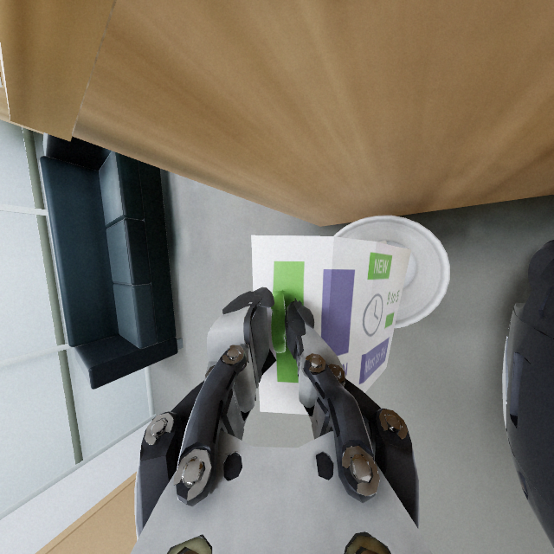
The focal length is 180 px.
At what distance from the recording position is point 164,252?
1.477 meters

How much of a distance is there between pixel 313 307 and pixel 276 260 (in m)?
0.045

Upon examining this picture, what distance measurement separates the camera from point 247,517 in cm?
4.2

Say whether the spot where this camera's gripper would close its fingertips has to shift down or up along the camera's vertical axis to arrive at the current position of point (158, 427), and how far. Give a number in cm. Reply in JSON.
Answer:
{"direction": "down", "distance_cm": 2.9}

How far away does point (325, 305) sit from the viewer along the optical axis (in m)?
0.131

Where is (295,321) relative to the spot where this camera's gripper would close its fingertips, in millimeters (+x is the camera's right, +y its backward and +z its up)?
(10, 22, -3)

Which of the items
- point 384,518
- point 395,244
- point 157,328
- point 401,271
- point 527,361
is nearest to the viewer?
point 384,518

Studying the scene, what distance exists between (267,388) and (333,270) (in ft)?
0.333

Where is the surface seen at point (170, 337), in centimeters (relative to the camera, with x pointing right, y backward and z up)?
(-92.7, -152.0, -52.2)

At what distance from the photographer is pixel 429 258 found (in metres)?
0.426

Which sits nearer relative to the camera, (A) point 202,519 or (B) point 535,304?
(A) point 202,519

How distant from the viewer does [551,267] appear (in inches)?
12.86

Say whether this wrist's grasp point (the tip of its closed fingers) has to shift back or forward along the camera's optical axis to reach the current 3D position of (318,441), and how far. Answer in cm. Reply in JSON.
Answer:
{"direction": "back", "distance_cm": 7.4}

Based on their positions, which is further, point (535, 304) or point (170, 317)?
point (170, 317)

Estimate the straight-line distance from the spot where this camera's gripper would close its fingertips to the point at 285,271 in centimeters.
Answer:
2.8

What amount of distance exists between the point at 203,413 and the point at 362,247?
14.5 cm

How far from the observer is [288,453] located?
0.170ft

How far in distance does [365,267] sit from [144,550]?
0.542 feet

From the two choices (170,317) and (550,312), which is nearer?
(550,312)

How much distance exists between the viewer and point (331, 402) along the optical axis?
59 mm

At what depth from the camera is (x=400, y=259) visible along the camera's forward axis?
19.4 centimetres

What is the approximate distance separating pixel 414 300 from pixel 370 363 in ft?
1.319

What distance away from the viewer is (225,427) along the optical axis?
2.43 inches

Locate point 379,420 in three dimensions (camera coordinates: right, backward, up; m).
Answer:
(0.038, -0.064, -0.053)

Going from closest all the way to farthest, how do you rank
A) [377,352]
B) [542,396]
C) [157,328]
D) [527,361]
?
[377,352] < [542,396] < [527,361] < [157,328]

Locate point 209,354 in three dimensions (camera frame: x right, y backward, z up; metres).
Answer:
(-0.032, -0.083, -0.037)

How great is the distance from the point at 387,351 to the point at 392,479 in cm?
18.0
